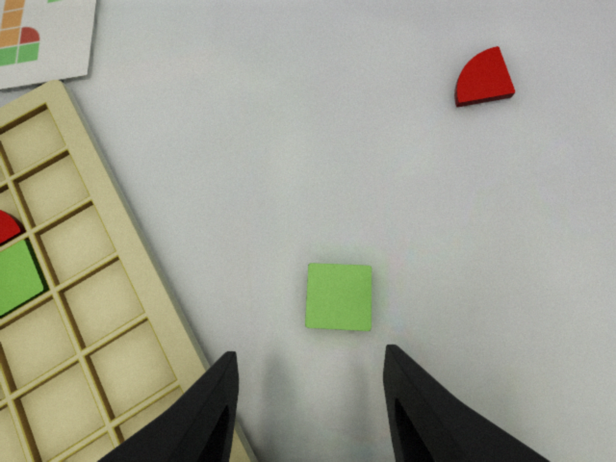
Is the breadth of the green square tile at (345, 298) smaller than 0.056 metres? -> yes
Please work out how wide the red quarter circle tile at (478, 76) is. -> about 0.023 metres
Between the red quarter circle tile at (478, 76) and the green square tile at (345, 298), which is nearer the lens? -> the green square tile
